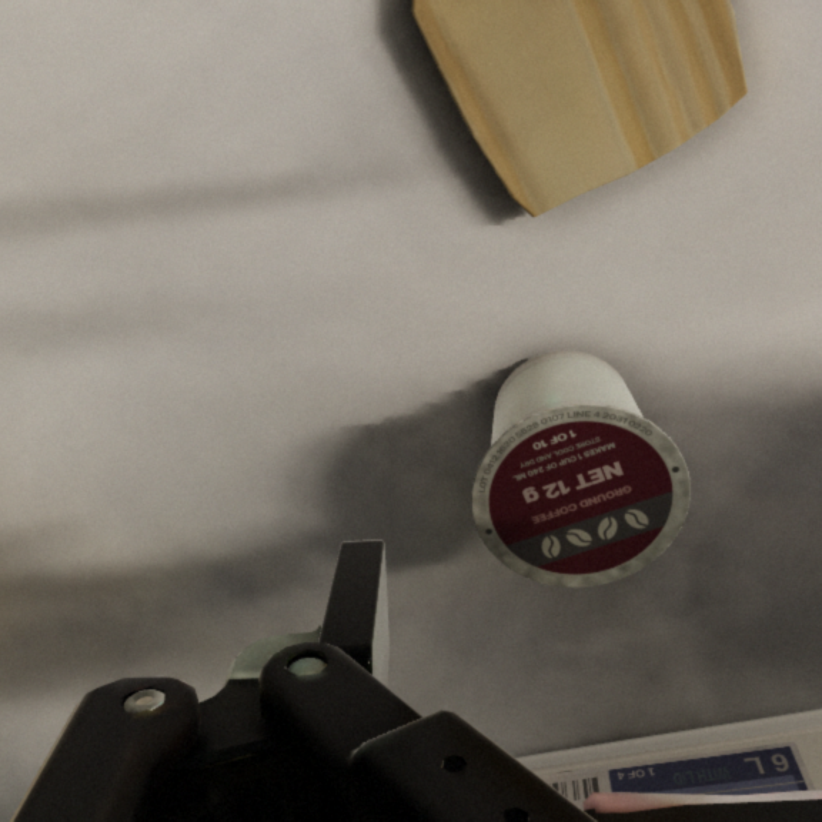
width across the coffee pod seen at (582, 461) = 5 cm
